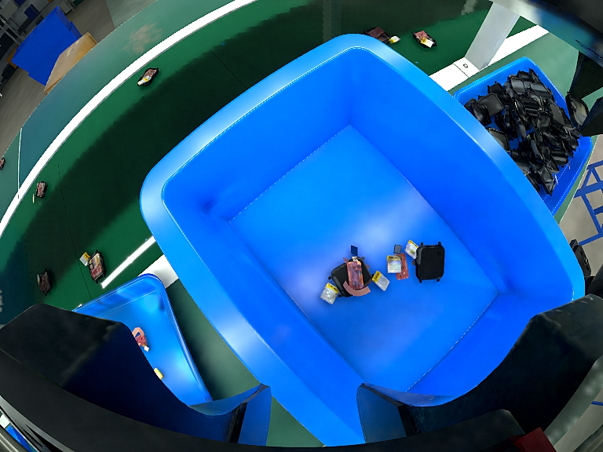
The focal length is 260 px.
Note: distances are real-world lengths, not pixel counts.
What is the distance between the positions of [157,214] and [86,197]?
1.030 feet

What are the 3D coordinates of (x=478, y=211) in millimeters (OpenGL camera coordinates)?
(193, 16, -238)

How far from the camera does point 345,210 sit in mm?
311

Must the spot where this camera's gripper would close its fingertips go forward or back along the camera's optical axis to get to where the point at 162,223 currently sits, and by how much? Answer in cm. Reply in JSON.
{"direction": "forward", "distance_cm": 8.4}

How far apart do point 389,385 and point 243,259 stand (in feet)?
0.768

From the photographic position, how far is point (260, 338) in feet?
0.567

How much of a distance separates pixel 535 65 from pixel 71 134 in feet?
3.392

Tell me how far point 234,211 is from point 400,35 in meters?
0.443

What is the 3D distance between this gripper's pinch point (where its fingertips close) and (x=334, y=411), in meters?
0.081

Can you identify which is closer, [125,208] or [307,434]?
[307,434]

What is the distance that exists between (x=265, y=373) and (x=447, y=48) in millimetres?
584

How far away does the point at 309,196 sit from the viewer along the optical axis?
317 mm

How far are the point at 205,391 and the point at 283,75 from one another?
354mm

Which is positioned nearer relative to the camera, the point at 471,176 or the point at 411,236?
the point at 471,176

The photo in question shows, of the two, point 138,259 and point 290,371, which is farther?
point 138,259

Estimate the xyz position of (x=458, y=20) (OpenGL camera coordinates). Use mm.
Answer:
(361, 475, -386)

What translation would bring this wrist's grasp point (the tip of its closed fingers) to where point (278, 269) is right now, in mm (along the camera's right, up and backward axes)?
(-33, 26, -192)

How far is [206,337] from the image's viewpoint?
0.972 feet

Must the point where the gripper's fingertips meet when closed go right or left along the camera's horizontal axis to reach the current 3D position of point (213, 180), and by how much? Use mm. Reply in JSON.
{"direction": "left", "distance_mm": 92}

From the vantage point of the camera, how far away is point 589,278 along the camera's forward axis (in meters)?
0.200

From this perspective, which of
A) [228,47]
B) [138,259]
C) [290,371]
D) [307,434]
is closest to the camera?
[290,371]

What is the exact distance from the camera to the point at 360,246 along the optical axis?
0.301m

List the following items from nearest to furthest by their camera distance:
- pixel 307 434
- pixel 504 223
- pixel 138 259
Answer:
1. pixel 504 223
2. pixel 307 434
3. pixel 138 259

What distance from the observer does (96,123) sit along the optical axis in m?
0.391

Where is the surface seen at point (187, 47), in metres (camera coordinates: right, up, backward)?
(-0.233, 0.365, -0.407)

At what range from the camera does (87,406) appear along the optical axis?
12 millimetres

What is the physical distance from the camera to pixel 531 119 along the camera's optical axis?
0.277 meters
